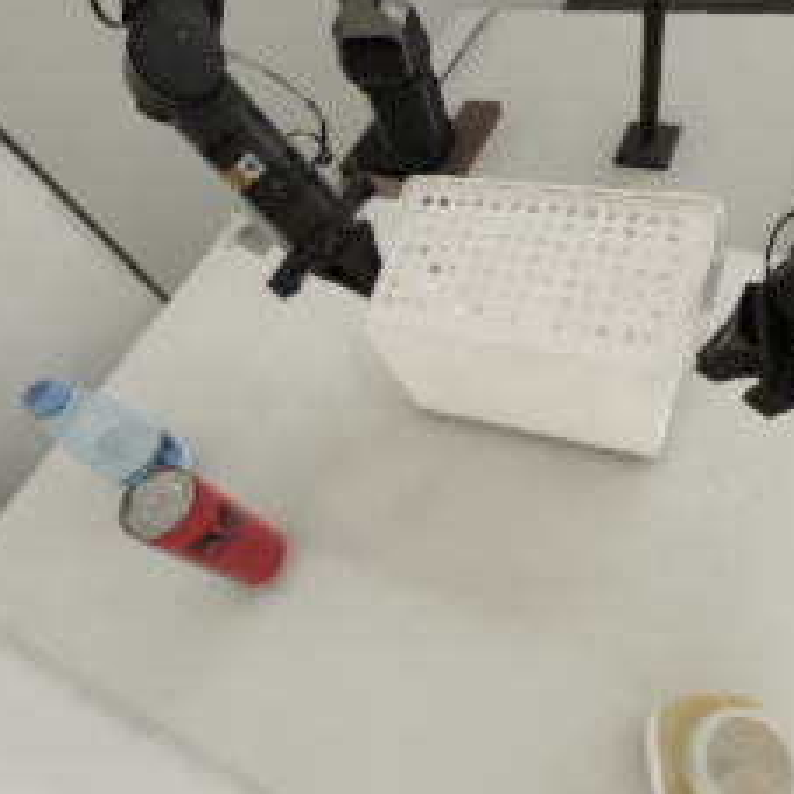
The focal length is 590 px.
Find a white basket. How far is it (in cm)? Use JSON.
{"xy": [603, 383], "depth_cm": 41.2}
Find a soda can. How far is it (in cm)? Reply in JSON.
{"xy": [218, 547], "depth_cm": 44.2}
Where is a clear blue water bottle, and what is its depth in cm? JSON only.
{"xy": [117, 459], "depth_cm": 51.8}
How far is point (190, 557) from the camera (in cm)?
43.3
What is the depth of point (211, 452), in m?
0.608
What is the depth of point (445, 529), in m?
0.516
